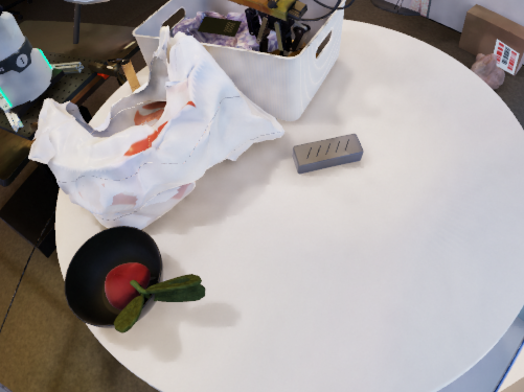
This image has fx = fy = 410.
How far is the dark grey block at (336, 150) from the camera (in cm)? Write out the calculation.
Actual size ≈ 12.7 cm
Opposite edges: (294, 160), (361, 145)
Size in pixels = √((361 - 294)² + (160 - 145)²) = 69 px
Distance from the camera = focal length × actual size / size in pixels = 410 × 12.7 / 69 = 75.5 cm
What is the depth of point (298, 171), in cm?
72.7
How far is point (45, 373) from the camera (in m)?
1.33
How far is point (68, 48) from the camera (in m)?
1.05
